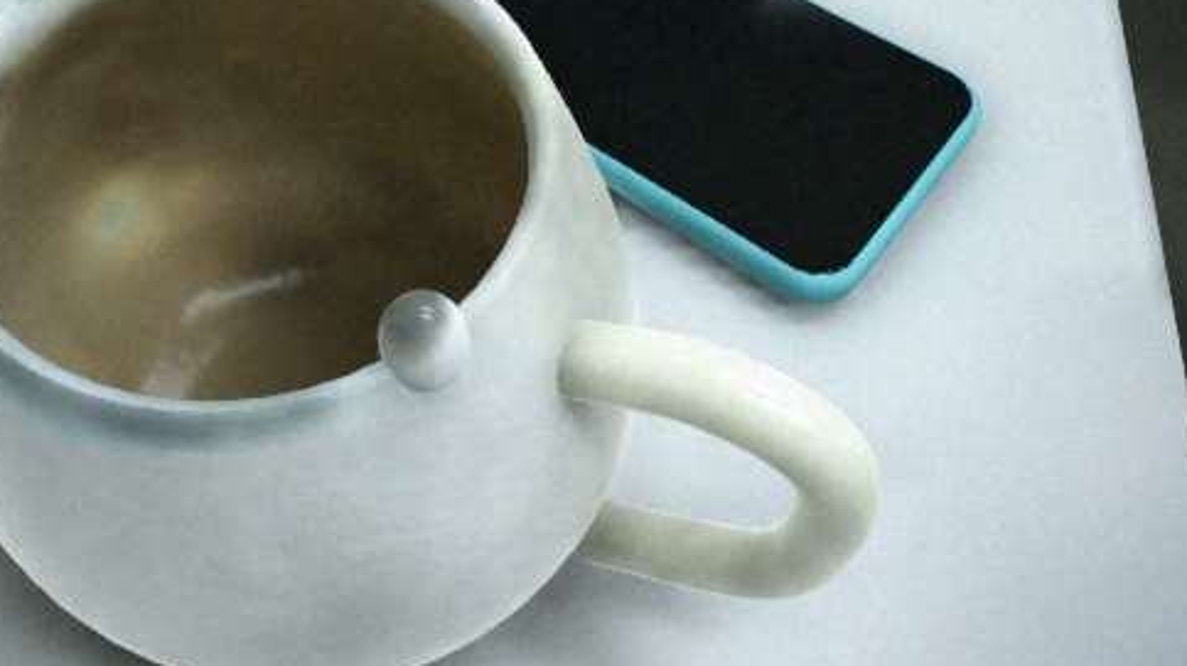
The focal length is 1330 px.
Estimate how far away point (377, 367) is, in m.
0.158
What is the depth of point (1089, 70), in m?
0.311
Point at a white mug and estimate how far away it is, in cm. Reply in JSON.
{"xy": [232, 455], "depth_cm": 15.9}
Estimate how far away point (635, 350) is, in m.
0.172
